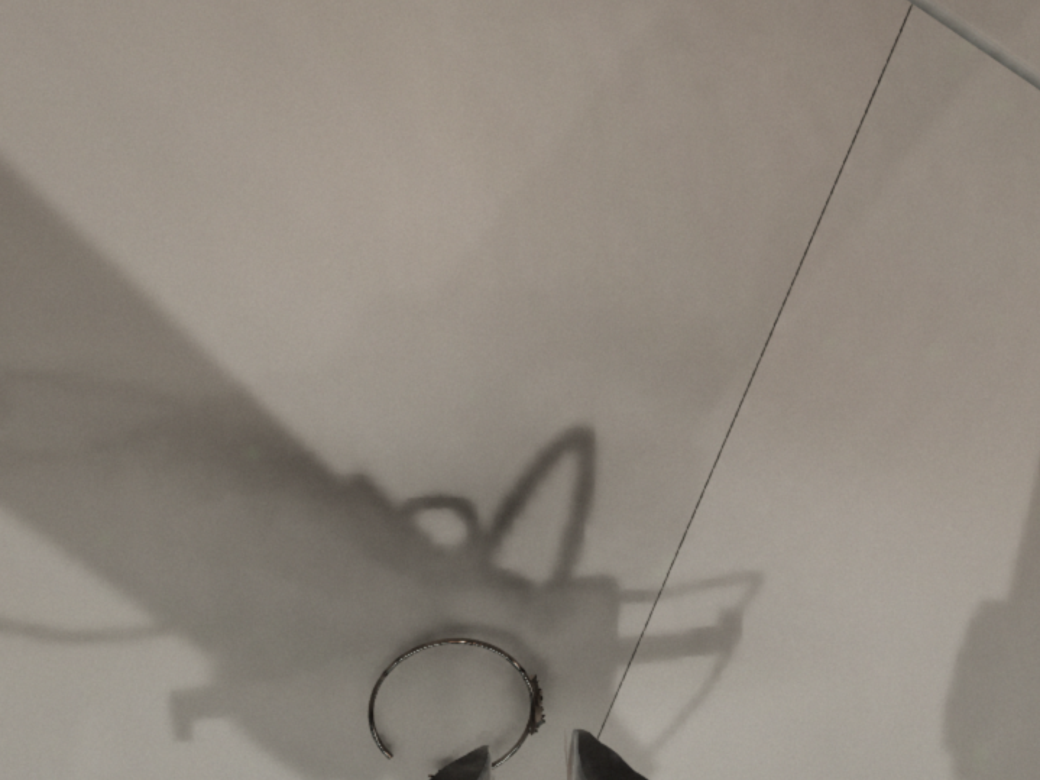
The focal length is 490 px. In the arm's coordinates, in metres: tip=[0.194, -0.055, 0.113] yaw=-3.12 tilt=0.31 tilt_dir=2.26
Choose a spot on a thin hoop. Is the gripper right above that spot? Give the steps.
Thin hoop: at (535, 691)
Spot straight below the gripper: (517, 668)
Gap right in the image: about 0.006 m
Gap up in the image: about -0.008 m
Image right, in the arm's axes = (cos(yaw), sin(yaw)) = (cos(-3.12), sin(-3.12)) = (-1.000, -0.022)
Image up, in the arm's axes = (-sin(yaw), cos(yaw)) = (0.022, -1.000)
Move = gap right * image right + gap up * image up = 0.006 * (-1.000, -0.022) + (-0.008) * (0.022, -1.000) = (-0.006, 0.008) m
Goal = tip + move = (0.194, -0.055) + (-0.006, 0.008) = (0.188, -0.047) m
Length of the move = sqrt((-0.006)^2 + 0.008^2) = 0.010 m
Lined up (within 0.02 m)? 0.010 < 0.02, so yes
